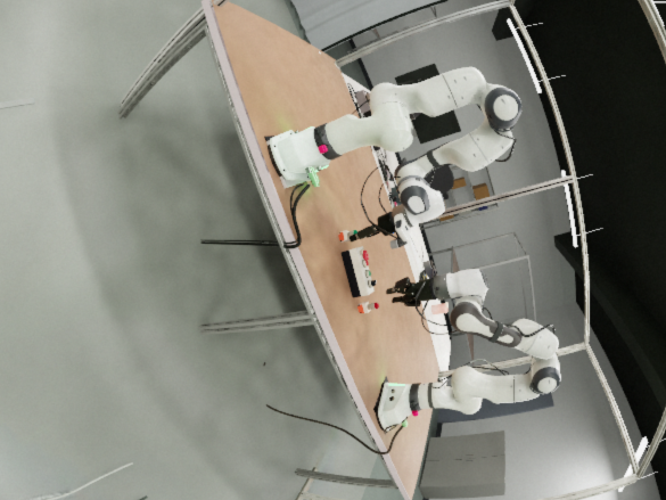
Query: So how far is the spot at (35, 300) from the spot at (235, 429), in centimeters?
Result: Roughly 107.7 cm in a straight line.
Query: So how far is the spot at (271, 56) from the spot at (286, 229), in centimeters?
Result: Roughly 70.2 cm in a straight line.
Query: So how far is the spot at (153, 140) from the spot at (228, 99), in centimeters?
Result: Roughly 69.7 cm in a straight line.
